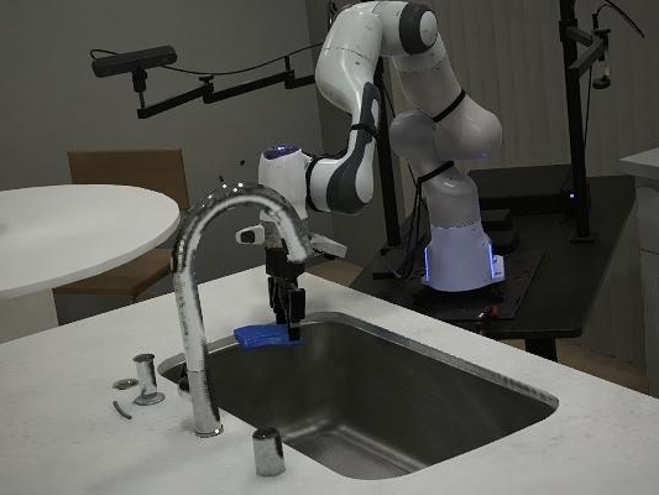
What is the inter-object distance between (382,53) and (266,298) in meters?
0.553

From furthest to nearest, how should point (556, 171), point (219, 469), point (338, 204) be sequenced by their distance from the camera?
point (556, 171) > point (338, 204) > point (219, 469)

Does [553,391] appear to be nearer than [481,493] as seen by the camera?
No

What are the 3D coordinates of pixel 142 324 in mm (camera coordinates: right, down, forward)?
(-375, 155, 2965)

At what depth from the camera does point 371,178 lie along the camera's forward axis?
8.896ft

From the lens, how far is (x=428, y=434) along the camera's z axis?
2713 mm

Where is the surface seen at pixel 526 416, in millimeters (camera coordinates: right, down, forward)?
(327, 281, 2452)

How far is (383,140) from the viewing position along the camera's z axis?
361.5cm

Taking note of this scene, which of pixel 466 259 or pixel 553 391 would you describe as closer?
pixel 553 391

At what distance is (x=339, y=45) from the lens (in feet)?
9.174

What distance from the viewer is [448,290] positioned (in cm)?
320.5

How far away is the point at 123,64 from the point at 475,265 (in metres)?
0.865

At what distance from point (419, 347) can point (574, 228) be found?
1115mm

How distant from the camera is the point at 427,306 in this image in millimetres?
3251

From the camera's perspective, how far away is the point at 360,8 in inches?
115.16

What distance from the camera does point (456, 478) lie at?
213.3 cm

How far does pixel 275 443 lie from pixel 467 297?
1152 mm
